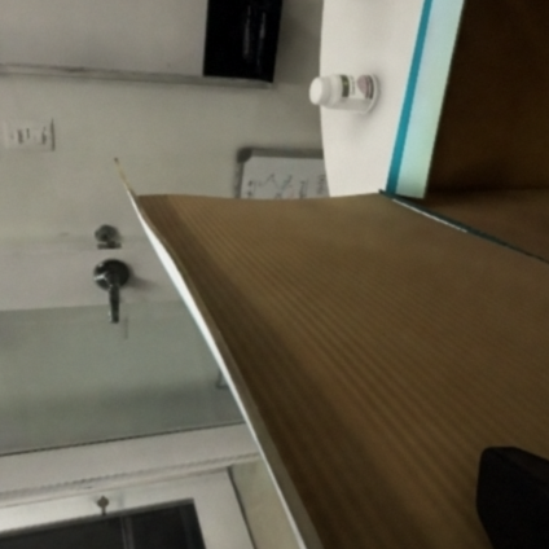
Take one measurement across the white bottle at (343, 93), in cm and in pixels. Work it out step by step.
Real span ~ 7.8 cm
Endpoints: (309, 93), (379, 93)
Span in pixels = 379 - 309 = 70 px
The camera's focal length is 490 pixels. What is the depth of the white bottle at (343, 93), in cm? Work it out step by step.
Depth = focal length * real span / span in pixels = 490 * 7.8 / 70 = 54.6 cm
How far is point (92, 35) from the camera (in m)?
1.197
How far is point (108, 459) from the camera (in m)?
1.670
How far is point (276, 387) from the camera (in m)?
0.101
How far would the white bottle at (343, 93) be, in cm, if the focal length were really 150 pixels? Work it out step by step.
Depth = focal length * real span / span in pixels = 150 * 7.8 / 70 = 16.7 cm
